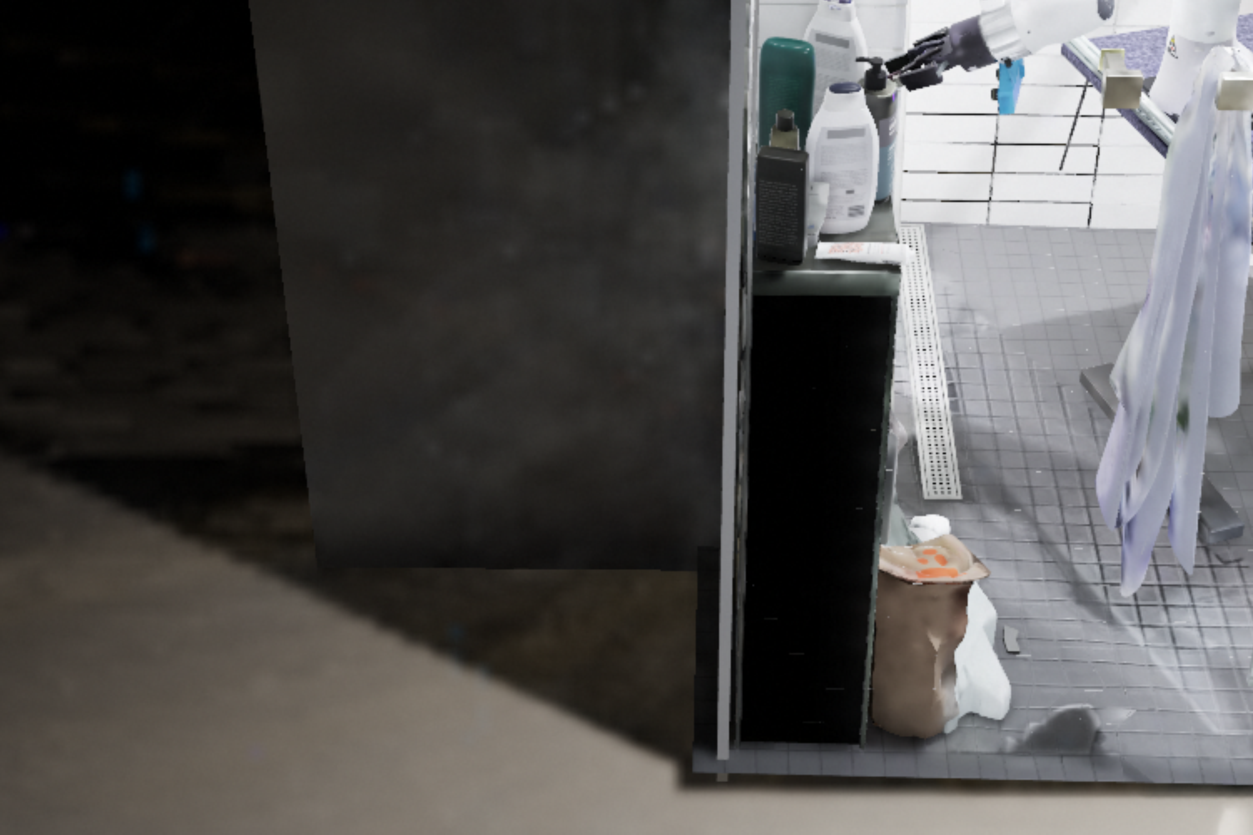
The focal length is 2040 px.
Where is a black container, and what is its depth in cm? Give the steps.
Location: (791, 207)
Edges: (781, 146), (781, 263)
Size in pixels = 263 - 146 = 117 px
Real size ≈ 16.8 cm
Depth = focal length × real size / size in pixels = 2040 × 16.8 / 117 = 292.9 cm
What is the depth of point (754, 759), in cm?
326.9
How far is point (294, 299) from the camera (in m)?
3.368
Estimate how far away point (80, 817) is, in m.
3.200
